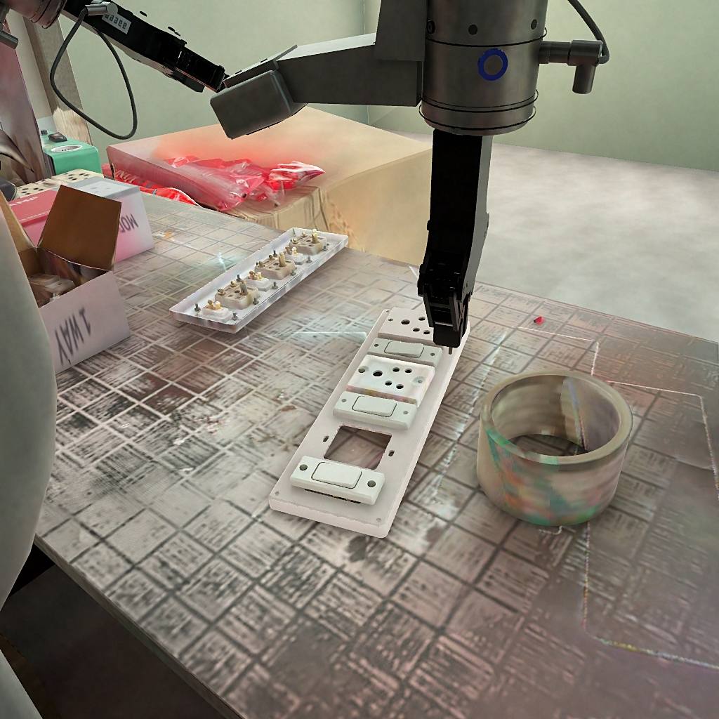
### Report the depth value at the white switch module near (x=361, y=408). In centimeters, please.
44.2 cm or so.

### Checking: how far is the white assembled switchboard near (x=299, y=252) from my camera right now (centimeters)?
Around 71.8 cm.

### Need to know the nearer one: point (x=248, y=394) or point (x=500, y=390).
The closer one is point (x=500, y=390).

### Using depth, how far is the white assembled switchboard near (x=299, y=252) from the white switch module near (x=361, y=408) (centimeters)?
Estimated: 32.6 cm.

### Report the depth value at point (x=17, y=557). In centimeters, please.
6.3 cm from the camera.

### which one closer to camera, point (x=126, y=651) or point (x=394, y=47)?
That would be point (x=394, y=47).

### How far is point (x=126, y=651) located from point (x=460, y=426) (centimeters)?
Somewhere around 102.5 cm.

